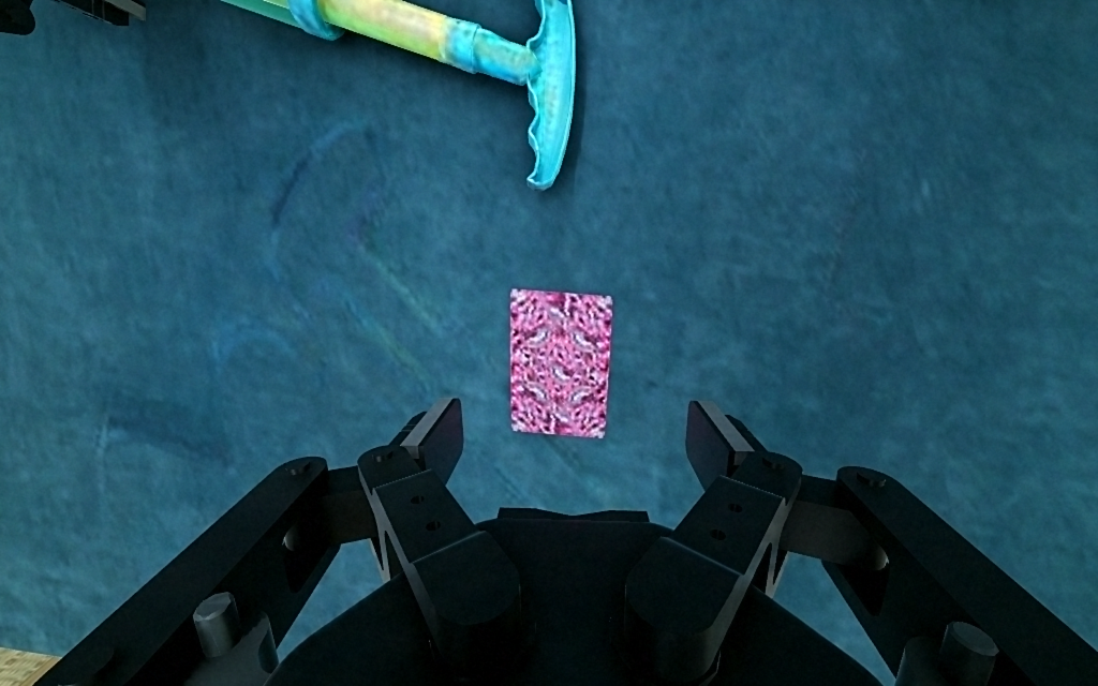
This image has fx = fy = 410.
**How far into the scene is the pink patterned card, counting from the camera in cm?**
24.3 centimeters

**Jaw opening for the pink patterned card in cm?**
5.7 centimeters

**What's the overall length of the pink patterned card in cm?**
8.6 centimeters

